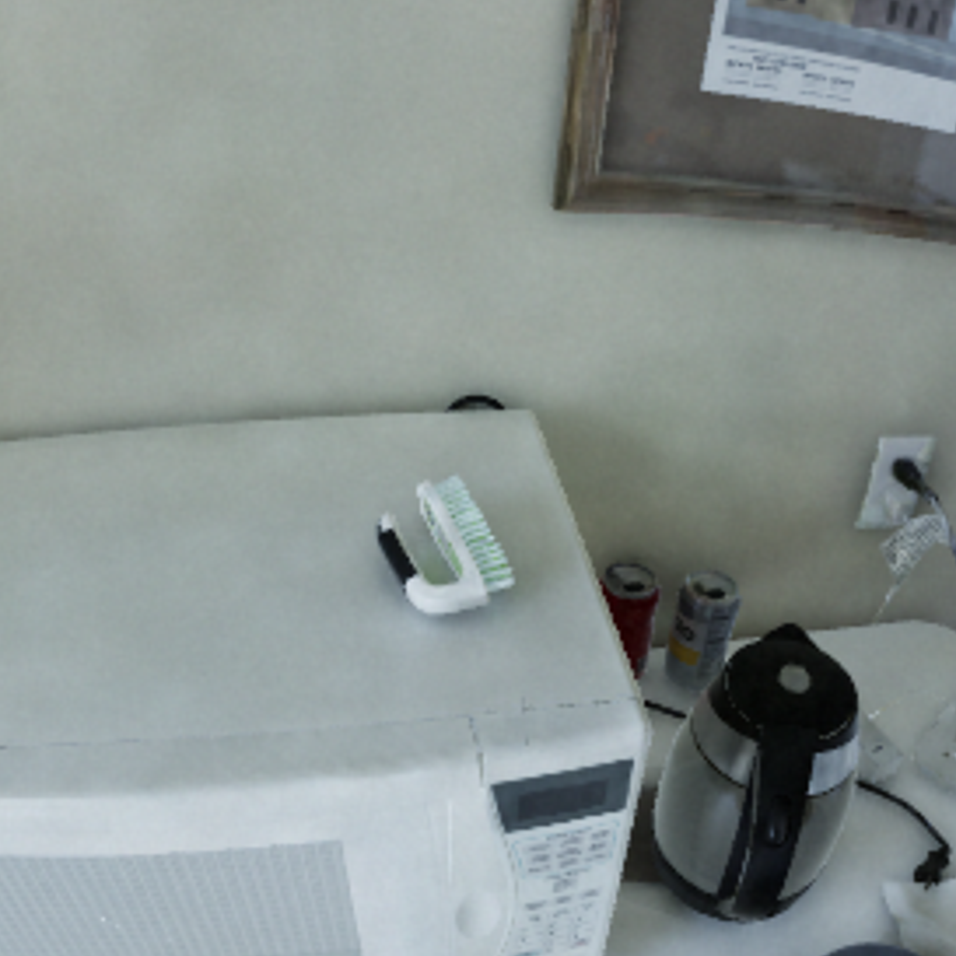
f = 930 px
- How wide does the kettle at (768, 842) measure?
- 14.9 cm
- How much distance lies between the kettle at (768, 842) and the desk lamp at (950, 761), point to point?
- 40.2 cm
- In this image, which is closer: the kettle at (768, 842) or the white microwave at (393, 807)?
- The white microwave
